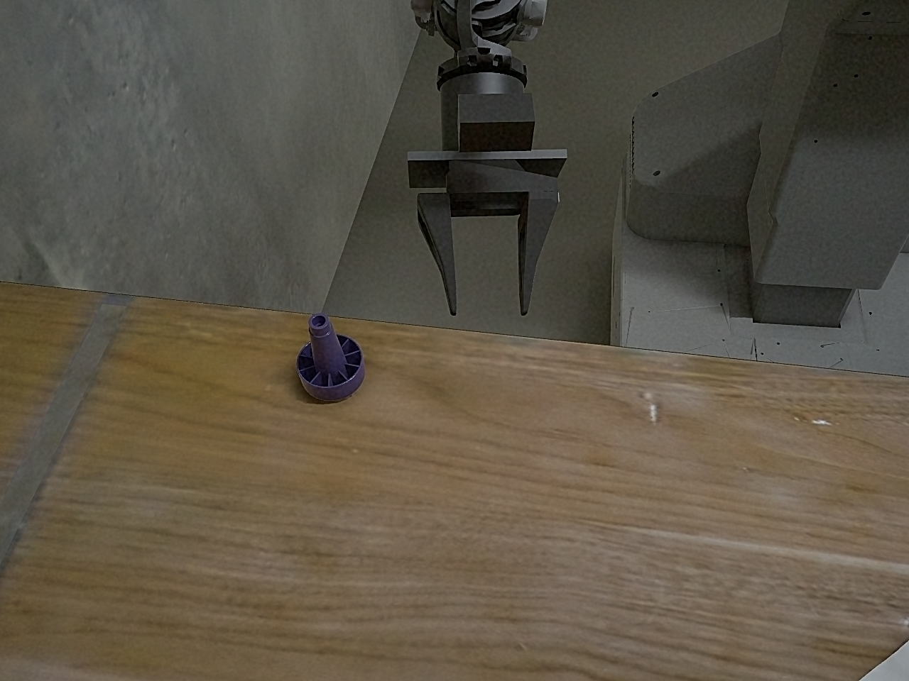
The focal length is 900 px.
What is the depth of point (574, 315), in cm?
161.8
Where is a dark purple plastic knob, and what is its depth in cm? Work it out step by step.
Location: (338, 356)
Edge pixels: (321, 399), (340, 334)
Size in pixels = sqrt((340 - 321)^2 + (399 - 334)^2) = 68 px
Physical size ≈ 3.8 cm
Distance from the camera = focal length * physical size / size in pixels = 900 * 3.8 / 68 = 50.3 cm
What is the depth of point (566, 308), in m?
1.628
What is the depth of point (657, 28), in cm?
211.8
